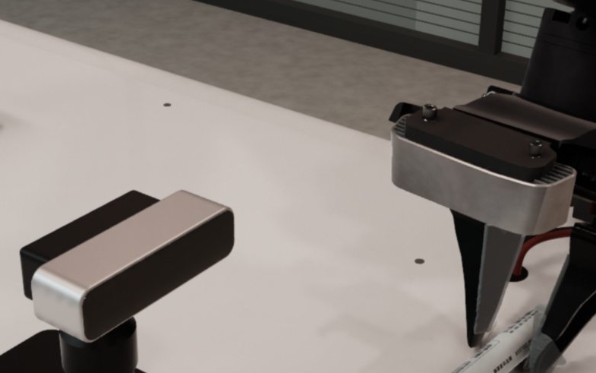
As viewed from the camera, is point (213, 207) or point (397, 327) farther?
point (397, 327)

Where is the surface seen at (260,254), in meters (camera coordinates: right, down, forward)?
(-0.020, 0.035, 0.625)

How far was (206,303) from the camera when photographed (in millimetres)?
583

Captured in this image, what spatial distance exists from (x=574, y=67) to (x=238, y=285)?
202 mm

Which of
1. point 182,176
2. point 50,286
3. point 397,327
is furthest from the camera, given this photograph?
point 182,176

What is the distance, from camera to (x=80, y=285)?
0.38 meters

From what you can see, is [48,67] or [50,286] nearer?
[50,286]

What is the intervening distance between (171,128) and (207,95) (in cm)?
5.8

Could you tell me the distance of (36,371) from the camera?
0.53 meters

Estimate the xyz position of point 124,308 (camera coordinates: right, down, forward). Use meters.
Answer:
(-0.057, 0.040, 0.393)

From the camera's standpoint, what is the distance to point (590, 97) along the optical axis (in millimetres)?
493

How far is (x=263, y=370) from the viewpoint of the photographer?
53.5 centimetres

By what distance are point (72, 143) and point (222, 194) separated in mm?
116

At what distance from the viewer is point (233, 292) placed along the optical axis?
0.59 metres

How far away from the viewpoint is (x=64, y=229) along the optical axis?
41.4 centimetres

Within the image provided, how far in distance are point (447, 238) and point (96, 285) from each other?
0.30 meters

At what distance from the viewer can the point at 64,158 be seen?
28.46 inches

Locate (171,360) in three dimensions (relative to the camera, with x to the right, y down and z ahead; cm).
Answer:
(-5.7, 7.8, 54.1)

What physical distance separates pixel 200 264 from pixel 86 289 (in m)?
0.06

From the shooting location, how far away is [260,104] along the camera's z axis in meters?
0.80

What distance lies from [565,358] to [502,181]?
141 mm

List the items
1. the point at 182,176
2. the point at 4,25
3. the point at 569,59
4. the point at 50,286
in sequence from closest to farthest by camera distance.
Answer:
the point at 50,286, the point at 569,59, the point at 182,176, the point at 4,25

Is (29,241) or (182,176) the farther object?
(182,176)
